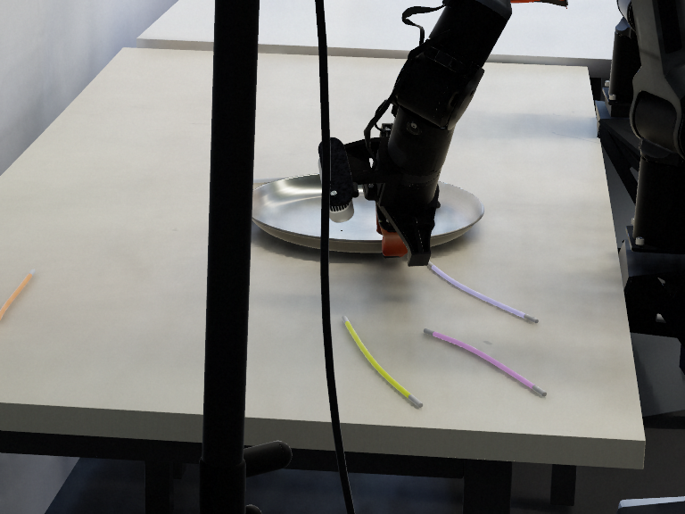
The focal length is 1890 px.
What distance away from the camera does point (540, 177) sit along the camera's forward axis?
2.22 metres

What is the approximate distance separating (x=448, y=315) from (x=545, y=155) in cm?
60.5

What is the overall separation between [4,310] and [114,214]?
12.93 inches

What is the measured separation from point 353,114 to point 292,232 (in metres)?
0.60

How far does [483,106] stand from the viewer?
2.56 m

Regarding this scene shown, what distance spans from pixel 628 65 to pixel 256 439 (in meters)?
1.05

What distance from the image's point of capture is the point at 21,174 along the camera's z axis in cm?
218.8

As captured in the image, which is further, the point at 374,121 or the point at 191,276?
the point at 191,276

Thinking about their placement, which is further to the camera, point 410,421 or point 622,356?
point 622,356

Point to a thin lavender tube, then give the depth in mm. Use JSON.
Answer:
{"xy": [504, 306], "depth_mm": 1773}

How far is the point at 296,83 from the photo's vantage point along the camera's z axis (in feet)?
8.75

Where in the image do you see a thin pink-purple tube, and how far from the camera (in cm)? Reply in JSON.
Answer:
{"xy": [469, 348], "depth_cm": 166.7}

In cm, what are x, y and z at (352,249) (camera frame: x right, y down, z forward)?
(1.0, -0.8, 191.4)

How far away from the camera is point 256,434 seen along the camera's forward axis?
4.996ft

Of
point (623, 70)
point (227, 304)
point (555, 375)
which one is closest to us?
point (227, 304)

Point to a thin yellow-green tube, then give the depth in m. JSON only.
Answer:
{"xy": [382, 372], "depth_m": 1.607}

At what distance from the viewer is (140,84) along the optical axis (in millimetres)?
2641

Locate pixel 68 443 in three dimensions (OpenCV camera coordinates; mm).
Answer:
(-232, 158, 1601)

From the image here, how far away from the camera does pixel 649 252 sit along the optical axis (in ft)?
6.27

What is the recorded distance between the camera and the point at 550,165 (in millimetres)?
2273
